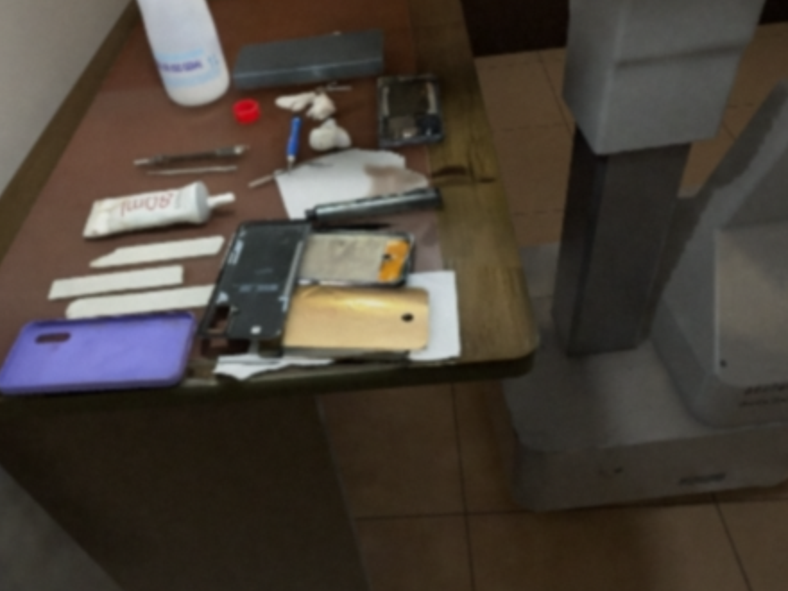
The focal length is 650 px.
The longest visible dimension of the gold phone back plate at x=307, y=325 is 118 mm.
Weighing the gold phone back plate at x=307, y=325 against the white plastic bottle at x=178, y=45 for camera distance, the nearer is the gold phone back plate.
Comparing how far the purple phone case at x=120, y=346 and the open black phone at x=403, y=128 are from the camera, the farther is the open black phone.
